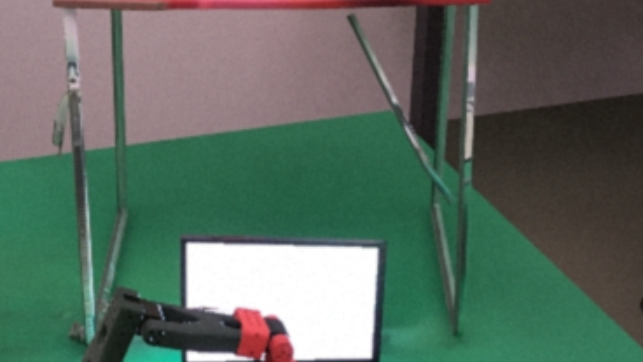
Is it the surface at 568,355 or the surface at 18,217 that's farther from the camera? The surface at 18,217.
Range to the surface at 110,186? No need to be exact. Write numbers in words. Two hundred twenty-two centimetres.
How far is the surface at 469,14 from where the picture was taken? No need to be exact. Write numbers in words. One hundred sixty-nine centimetres.
